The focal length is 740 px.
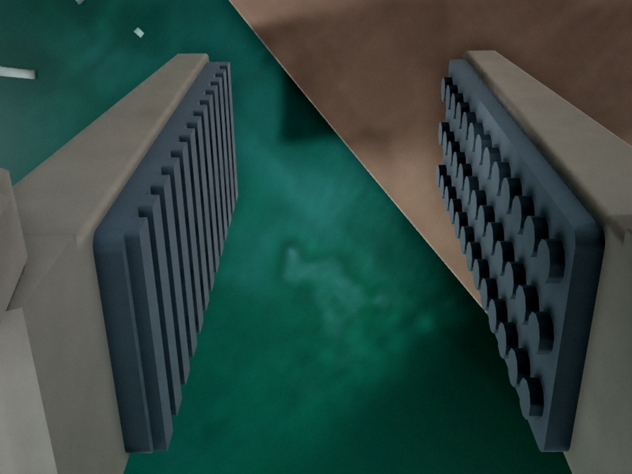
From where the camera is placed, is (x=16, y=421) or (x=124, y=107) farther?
(x=124, y=107)

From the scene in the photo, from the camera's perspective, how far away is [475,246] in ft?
0.257

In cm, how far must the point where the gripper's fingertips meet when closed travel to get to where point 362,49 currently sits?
1.7

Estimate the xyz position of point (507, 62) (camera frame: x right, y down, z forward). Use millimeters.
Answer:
(24, -22, 91)

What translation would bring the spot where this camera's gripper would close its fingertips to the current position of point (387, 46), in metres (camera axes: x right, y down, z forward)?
(0.008, -0.014, 0.009)

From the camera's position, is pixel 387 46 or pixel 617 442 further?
pixel 387 46

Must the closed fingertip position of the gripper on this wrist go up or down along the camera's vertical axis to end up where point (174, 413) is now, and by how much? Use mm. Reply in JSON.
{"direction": "down", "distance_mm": 29}

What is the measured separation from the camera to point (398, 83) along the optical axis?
0.111 m

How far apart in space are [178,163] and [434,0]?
6.0 cm

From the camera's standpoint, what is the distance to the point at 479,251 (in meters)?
0.078

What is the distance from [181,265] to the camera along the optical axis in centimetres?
6.4

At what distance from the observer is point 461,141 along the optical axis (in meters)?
0.089

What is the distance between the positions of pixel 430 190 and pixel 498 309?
0.052 meters

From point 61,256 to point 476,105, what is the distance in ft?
0.169

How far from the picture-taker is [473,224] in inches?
3.24

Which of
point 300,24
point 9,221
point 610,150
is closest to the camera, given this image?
point 9,221

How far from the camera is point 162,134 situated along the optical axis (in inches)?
2.70

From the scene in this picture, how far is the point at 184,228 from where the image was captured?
65 millimetres

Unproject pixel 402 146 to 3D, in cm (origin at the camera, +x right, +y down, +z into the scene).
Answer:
(1.3, -1.4, 11.4)

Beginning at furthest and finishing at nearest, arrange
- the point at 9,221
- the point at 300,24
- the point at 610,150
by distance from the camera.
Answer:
the point at 300,24 > the point at 610,150 > the point at 9,221

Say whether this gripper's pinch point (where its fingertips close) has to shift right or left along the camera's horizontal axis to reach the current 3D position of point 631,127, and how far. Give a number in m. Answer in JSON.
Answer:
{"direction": "right", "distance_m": 0.046}

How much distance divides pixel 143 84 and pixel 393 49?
1.66 inches

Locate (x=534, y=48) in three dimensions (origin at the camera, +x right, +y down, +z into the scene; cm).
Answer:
(3.3, -2.8, 11.0)

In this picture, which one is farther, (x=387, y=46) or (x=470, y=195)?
(x=387, y=46)

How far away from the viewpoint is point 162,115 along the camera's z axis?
2.82 inches
